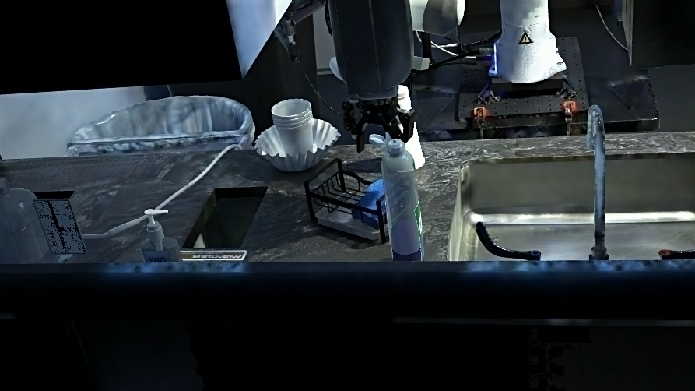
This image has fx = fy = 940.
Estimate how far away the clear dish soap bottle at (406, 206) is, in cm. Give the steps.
Real span ≈ 5.7 cm
Edge pixels: (386, 208), (419, 205)
Span in pixels = √((419 − 386)² + (208 − 205)²) = 33 px
Distance from the camera = focal length × real span / span in pixels = 940 × 5.7 / 33 = 162.4 cm
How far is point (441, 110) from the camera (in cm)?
235.6
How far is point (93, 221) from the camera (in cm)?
204.4
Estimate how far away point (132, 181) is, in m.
2.18
